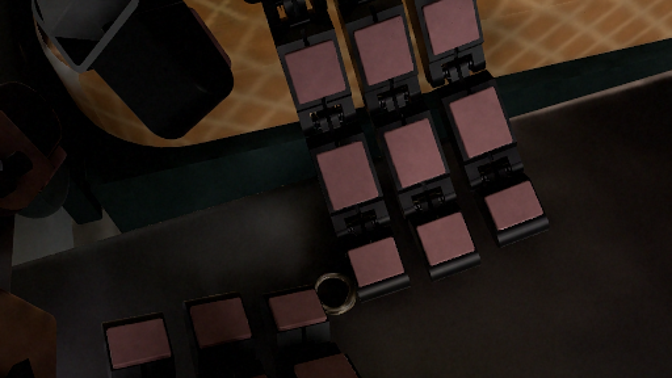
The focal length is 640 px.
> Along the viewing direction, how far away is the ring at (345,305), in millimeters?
319mm.
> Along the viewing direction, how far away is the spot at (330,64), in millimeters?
299mm.
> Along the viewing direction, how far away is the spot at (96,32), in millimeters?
171mm.
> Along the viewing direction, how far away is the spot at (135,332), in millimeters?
275mm.
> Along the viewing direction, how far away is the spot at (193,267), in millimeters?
337mm.
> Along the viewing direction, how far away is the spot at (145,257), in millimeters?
339mm.
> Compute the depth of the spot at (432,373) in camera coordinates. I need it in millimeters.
316mm.
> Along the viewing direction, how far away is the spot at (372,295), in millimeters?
317mm.
